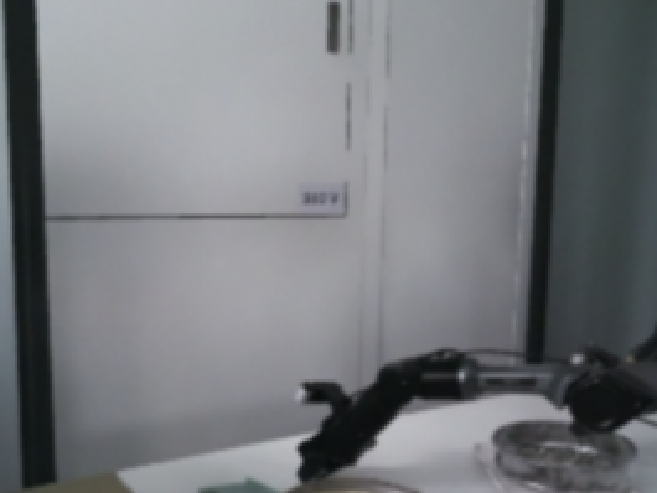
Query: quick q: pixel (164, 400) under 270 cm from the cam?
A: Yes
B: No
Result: A
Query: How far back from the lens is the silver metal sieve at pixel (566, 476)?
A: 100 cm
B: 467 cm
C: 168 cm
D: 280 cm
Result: A
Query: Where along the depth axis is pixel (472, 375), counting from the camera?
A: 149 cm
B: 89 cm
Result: B
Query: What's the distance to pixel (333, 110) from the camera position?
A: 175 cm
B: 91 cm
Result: A
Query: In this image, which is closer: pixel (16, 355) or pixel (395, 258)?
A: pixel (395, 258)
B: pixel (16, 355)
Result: B
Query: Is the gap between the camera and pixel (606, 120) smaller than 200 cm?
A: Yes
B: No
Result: B
